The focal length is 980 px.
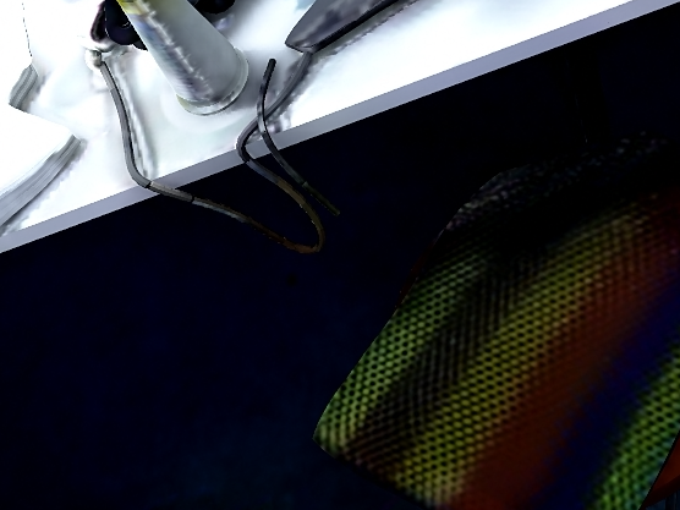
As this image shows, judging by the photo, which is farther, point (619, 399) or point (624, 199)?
point (624, 199)

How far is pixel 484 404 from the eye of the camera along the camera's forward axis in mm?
816

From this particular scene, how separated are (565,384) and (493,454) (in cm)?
8.2

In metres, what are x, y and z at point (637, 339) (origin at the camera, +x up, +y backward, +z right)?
(-0.068, -0.794, 0.240)

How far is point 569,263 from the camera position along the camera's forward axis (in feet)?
2.77

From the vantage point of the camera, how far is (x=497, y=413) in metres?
0.81

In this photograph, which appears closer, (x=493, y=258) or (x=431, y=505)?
(x=431, y=505)

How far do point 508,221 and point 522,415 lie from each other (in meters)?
0.18

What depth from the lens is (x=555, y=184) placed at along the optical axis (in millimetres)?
884

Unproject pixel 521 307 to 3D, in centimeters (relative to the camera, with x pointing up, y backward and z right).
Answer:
(-4.5, -84.0, 15.5)

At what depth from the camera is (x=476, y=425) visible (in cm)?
81.2

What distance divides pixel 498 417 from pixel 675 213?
0.23 m

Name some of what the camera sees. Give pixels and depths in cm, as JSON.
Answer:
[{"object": "striped woven fabric", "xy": [486, 355], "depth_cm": 83.2}, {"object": "white thread cone", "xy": [191, 60], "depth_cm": 71.3}]

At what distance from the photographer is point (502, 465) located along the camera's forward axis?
0.79 metres

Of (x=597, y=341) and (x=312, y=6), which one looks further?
(x=597, y=341)

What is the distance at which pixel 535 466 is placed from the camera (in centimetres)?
78.2

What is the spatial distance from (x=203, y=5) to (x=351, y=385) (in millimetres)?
345

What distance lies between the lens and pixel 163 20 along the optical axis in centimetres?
68.1
